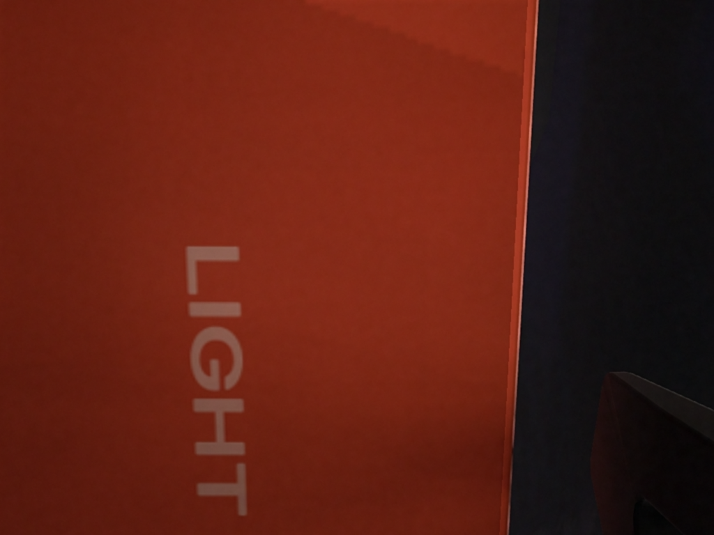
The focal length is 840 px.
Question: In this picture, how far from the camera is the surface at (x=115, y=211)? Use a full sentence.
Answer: The z-distance from the camera to the surface at (x=115, y=211) is 7.9 centimetres.

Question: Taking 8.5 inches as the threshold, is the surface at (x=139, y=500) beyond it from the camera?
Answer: no

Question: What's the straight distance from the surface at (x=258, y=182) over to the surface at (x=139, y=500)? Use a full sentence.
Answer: As the crow flies, the surface at (x=258, y=182) to the surface at (x=139, y=500) is 3.6 centimetres.

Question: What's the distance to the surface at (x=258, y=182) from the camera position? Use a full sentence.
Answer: Looking through the camera, the surface at (x=258, y=182) is about 7.9 centimetres away.

